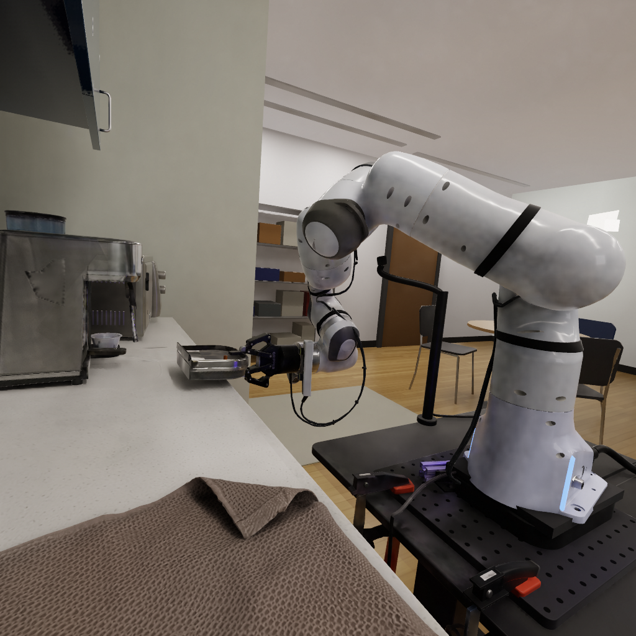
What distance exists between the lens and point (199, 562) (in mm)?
329

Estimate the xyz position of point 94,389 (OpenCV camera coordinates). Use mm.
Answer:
(-451, 144, 736)

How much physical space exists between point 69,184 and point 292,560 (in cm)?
161.6

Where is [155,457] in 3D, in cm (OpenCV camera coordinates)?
(-22.5, 19.4, 50.5)

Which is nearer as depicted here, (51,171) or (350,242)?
(350,242)

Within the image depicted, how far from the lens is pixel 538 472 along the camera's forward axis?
0.497 meters

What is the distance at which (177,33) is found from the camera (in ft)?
4.960

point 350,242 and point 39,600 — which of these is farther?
point 350,242

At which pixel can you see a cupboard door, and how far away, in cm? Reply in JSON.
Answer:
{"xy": [83, 15], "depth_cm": 46.7}

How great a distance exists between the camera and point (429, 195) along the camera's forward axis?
51.0cm

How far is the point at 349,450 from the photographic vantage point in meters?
0.728

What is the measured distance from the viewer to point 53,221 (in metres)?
0.865

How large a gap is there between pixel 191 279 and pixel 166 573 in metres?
1.506

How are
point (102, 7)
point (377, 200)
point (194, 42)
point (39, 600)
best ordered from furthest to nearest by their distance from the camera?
point (194, 42) > point (102, 7) > point (377, 200) > point (39, 600)

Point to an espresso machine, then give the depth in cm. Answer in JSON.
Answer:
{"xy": [35, 281], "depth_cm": 68.9}

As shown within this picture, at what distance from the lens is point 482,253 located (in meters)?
0.493

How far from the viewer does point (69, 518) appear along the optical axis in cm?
38.0

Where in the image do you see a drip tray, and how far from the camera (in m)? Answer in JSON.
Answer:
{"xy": [233, 368], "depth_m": 0.787}

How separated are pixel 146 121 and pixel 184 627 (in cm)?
173.0

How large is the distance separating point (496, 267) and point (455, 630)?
18.25 inches
